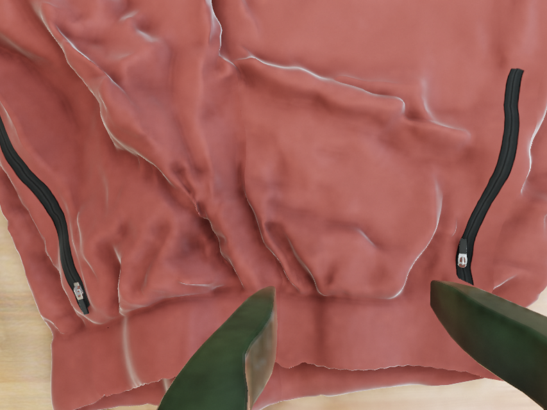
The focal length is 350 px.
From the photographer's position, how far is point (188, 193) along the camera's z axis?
212 mm

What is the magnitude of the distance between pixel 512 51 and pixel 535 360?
0.688 feet

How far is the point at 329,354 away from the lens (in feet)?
0.73

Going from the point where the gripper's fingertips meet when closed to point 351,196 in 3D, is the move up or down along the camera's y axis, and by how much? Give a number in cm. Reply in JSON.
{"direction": "up", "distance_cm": 4.9}

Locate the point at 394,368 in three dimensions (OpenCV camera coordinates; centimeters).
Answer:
(8.5, 11.6, 24.0)

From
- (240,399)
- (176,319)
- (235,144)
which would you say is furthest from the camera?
(235,144)

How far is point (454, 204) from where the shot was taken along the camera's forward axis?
237mm

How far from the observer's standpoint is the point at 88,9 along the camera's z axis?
0.656 ft

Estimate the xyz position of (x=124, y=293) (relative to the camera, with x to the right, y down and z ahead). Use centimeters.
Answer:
(-8.9, 5.3, 21.4)

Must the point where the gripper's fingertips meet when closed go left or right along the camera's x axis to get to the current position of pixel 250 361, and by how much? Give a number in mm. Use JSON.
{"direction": "left", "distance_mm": 42}

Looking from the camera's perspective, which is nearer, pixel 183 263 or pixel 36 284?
pixel 183 263

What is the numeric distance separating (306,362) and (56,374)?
0.17 m

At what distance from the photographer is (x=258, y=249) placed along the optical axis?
0.23 meters

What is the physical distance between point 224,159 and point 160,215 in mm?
54

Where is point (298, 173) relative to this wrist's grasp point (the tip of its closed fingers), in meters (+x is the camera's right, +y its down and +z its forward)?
(-0.019, -0.065, 0.082)

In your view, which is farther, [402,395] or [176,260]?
[402,395]

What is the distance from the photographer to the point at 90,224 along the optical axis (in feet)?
0.72

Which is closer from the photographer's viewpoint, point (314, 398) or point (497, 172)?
point (497, 172)

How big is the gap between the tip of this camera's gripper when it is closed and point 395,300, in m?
0.10

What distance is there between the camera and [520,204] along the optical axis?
22.5cm

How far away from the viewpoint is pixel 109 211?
0.713 ft

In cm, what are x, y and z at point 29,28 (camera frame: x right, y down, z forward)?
(-13.8, -10.0, 20.5)

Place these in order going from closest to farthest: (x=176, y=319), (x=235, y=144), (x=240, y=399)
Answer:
(x=240, y=399)
(x=176, y=319)
(x=235, y=144)

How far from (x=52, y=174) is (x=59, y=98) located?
49 mm

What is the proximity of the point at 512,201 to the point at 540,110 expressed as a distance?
0.06 m

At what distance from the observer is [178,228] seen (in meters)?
0.21

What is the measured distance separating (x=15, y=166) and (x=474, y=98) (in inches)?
11.98
